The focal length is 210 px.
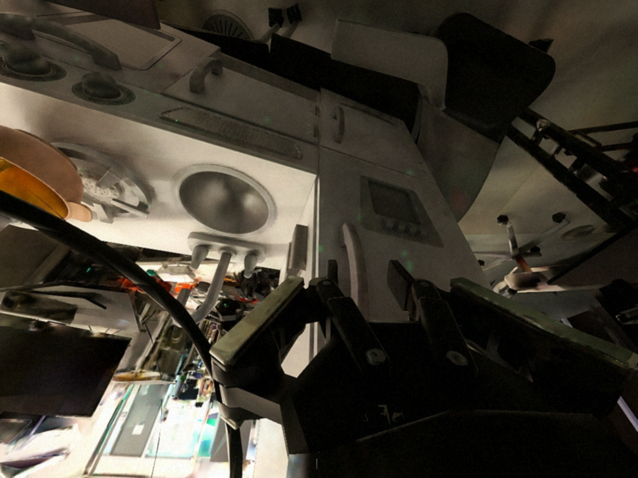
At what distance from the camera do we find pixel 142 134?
25.8 cm

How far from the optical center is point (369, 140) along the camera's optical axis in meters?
0.443

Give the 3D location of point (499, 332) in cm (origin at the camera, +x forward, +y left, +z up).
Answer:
(9.3, -8.1, -4.2)

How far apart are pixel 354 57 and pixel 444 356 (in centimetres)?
48.3

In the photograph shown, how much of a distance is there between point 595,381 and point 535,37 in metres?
1.352

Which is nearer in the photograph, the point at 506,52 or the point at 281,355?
the point at 281,355

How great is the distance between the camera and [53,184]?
227mm

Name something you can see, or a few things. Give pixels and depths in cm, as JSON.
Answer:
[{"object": "bowl", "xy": [25, 157], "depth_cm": 21.0}, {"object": "oven knob", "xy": [9, 51], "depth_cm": 22.6}, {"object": "tap knob", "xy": [199, 253], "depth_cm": 40.5}, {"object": "cabinet door", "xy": [348, 124], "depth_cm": 45.7}, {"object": "toy sink basin", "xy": [250, 216], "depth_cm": 42.2}, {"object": "tap spout", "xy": [217, 277], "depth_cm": 39.2}]

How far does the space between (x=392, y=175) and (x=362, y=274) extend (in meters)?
0.267

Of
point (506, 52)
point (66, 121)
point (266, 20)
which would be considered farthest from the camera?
point (266, 20)

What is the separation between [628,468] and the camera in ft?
0.090

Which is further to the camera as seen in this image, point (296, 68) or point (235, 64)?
point (296, 68)

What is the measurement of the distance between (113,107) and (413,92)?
0.663 m

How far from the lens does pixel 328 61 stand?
53.2 centimetres

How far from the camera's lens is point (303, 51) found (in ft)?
1.697

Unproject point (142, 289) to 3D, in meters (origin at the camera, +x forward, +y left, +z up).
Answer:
(0.078, 0.066, -0.019)

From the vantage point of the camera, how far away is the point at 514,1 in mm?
741

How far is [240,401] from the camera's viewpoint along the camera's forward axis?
0.071 meters
